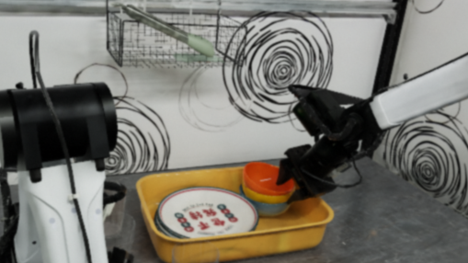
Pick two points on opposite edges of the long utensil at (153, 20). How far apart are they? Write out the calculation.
True size ≈ 21.4 cm
Edges: (114, 1), (214, 51)
Size in the image = √((214 − 114)² + (51 − 1)²) = 112 px
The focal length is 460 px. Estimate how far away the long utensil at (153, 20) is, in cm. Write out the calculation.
Distance from the camera = focal length × true size ÷ size in the image = 460 × 21.4 ÷ 112 = 87.9 cm
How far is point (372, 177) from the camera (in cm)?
120.1
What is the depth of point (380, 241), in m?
0.924
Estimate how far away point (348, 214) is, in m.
1.014
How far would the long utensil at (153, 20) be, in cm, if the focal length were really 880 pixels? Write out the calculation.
Distance from the camera = focal length × true size ÷ size in the image = 880 × 21.4 ÷ 112 = 168.1 cm
